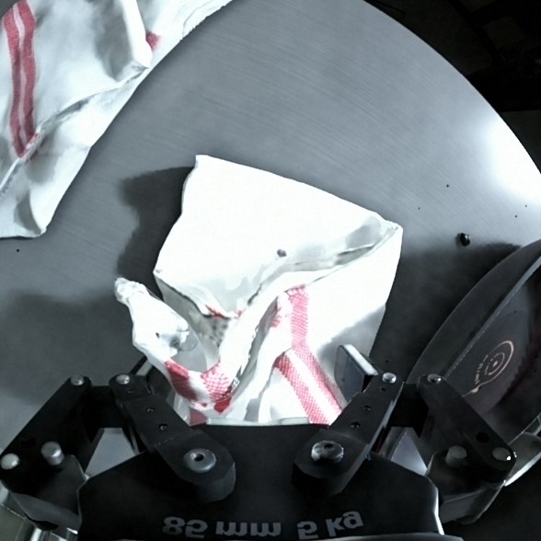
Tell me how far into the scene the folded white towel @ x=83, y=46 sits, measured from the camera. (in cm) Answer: 8.6
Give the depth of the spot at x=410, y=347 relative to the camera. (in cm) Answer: 19.5
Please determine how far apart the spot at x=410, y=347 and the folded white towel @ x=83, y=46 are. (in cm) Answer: 30.0
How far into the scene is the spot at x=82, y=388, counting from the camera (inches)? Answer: 2.9
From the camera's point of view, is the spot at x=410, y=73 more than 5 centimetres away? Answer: Yes
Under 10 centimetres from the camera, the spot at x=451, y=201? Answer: No
